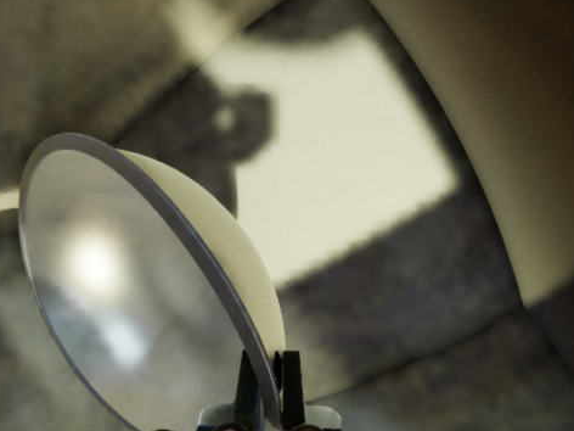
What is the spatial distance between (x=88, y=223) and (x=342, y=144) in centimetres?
18.2

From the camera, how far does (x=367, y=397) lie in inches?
9.36

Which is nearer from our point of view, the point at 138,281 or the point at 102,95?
the point at 102,95

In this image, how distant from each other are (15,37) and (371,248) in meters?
0.234

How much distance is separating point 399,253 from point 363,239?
0.029 m

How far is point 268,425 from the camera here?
100 mm

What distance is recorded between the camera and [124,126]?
0.215 meters

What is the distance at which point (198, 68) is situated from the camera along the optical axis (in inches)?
8.14

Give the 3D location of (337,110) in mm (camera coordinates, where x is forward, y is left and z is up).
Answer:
(199, -33, 69)

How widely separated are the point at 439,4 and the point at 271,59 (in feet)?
0.405

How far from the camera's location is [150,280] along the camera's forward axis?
0.217m

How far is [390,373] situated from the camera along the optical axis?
0.249 metres

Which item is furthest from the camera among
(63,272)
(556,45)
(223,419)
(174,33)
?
(63,272)

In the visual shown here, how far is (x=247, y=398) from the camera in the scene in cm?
9.3

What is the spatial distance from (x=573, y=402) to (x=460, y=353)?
11.0cm

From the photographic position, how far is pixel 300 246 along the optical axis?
0.231 metres

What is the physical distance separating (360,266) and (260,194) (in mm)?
89

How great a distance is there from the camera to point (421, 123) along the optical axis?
0.624ft

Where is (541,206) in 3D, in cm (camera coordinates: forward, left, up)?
(11.1, -11.4, 0.4)

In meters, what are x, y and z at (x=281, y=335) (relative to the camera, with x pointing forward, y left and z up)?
(0.121, 0.002, -0.048)

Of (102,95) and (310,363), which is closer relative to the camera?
(102,95)

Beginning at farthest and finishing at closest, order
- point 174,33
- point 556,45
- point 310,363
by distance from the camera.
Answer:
1. point 310,363
2. point 174,33
3. point 556,45

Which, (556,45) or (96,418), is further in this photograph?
(96,418)
